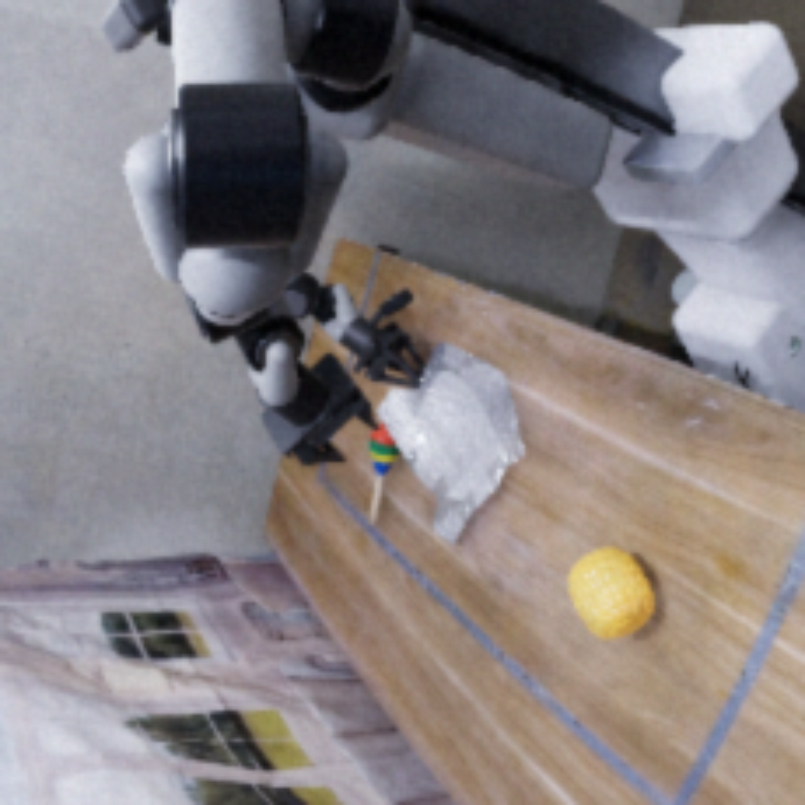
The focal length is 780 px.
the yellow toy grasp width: 3.2 inches
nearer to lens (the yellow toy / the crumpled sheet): the yellow toy
